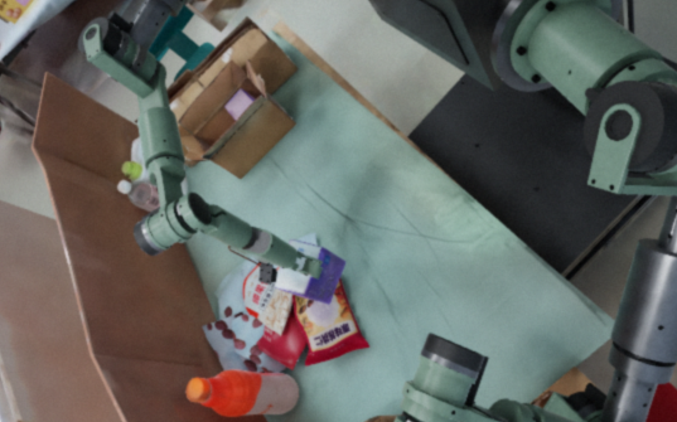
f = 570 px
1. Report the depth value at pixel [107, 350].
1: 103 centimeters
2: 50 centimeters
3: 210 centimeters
1: 103 centimeters
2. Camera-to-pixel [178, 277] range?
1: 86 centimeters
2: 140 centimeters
2: 140 centimeters
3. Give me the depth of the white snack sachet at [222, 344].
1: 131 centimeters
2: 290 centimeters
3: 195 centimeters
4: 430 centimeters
1: 131 centimeters
